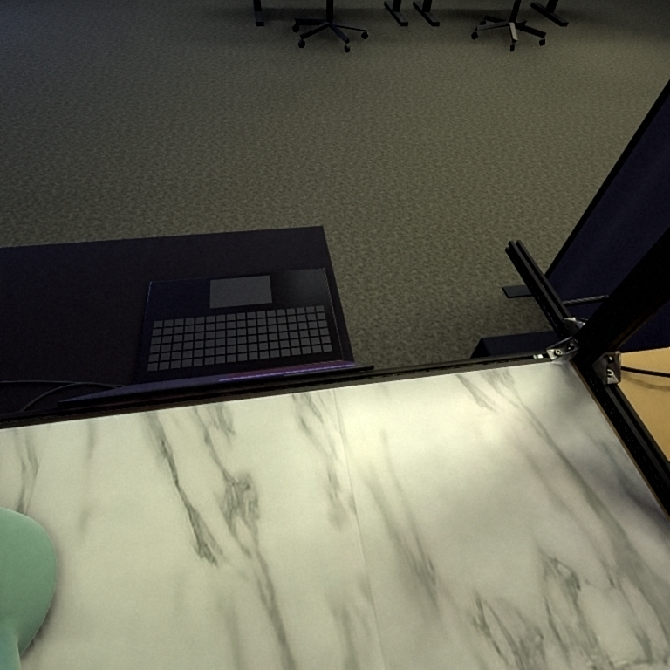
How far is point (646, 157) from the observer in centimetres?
112.6

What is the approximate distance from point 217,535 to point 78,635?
12.3cm

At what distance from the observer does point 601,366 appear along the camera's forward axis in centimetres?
46.5

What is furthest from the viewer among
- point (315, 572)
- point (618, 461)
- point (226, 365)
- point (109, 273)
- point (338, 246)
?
point (338, 246)

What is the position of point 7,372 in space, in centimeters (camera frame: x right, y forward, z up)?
(-56.4, 68.7, -6.4)

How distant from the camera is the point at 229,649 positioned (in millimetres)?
320

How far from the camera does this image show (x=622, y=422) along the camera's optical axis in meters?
0.445

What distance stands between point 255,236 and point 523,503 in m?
0.762

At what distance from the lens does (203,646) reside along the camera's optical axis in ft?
1.053

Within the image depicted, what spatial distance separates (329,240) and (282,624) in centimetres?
160.5

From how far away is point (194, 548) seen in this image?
0.363m

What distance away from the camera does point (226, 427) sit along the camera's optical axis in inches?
17.09

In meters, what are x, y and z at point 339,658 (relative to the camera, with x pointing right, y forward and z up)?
(0.004, 0.320, -0.260)

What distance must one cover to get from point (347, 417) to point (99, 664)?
11.48 inches

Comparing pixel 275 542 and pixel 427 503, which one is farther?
pixel 427 503

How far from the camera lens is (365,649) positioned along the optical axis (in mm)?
324

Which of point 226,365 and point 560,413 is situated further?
point 226,365
